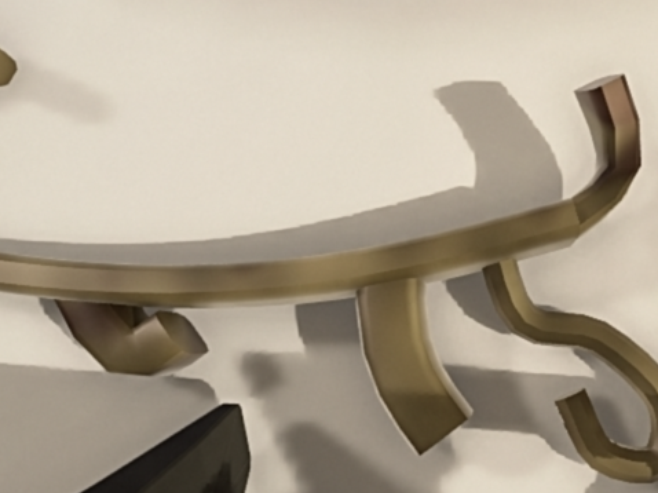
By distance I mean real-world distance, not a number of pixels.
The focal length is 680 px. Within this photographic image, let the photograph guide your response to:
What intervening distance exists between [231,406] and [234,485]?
13 millimetres

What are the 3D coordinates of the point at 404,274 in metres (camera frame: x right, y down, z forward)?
(0.012, 0.005, 0.104)

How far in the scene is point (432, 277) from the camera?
10.9cm

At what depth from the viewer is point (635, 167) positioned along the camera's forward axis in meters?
0.10

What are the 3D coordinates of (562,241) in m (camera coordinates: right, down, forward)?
(0.037, -0.001, 0.102)

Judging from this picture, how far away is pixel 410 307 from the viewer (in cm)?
10.5

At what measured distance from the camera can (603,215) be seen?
0.10m

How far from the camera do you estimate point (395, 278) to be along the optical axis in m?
0.10

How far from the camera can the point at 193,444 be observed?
0.10 m

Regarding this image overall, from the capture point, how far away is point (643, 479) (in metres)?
0.10

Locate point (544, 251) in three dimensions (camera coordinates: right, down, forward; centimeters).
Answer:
(3.6, 0.1, 10.8)

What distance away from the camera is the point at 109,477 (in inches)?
3.51

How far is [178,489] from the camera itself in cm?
9.3
